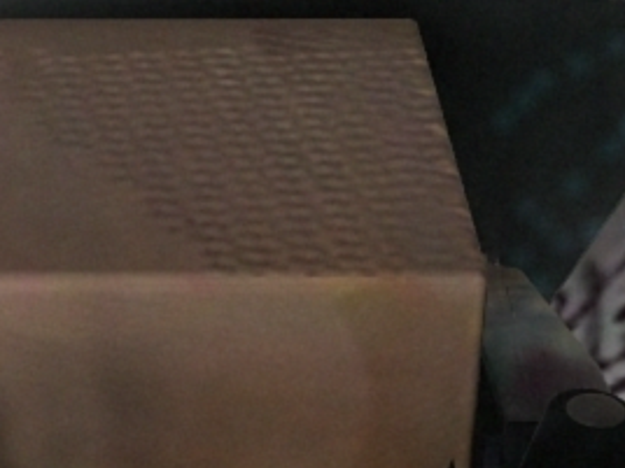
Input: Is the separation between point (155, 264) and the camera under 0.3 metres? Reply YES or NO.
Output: YES
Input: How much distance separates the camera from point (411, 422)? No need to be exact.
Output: Roughly 0.16 metres.
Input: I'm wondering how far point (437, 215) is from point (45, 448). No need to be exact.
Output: Roughly 0.04 metres.
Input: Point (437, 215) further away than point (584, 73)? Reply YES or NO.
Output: NO
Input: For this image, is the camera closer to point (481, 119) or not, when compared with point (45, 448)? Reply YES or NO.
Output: NO
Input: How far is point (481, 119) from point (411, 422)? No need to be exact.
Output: Looks like 0.07 metres.
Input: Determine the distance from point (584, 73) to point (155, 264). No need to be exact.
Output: Roughly 0.08 metres.
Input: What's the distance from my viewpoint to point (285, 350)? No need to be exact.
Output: Depth: 0.15 metres.
